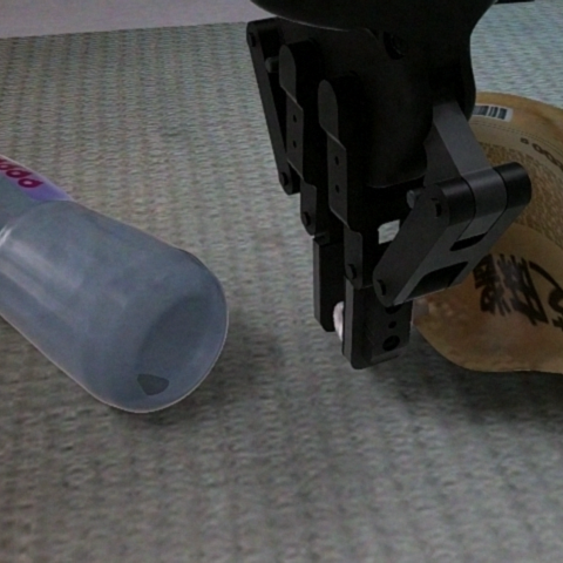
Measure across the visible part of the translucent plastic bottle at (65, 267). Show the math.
True span: about 5.2 cm
Edge pixels: (28, 339), (96, 209)
Apparent span = sqrt((96 - 28)^2 + (339 - 209)^2) = 147 px
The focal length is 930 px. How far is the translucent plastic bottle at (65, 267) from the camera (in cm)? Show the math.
Distance = focal length * true span / apparent span = 930 * 5.2 / 147 = 32.9 cm
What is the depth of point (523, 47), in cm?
58.5
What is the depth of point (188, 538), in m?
0.28
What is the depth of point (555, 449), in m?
0.31
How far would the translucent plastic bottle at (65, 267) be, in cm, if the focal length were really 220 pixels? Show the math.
Distance = focal length * true span / apparent span = 220 * 5.2 / 147 = 7.8 cm
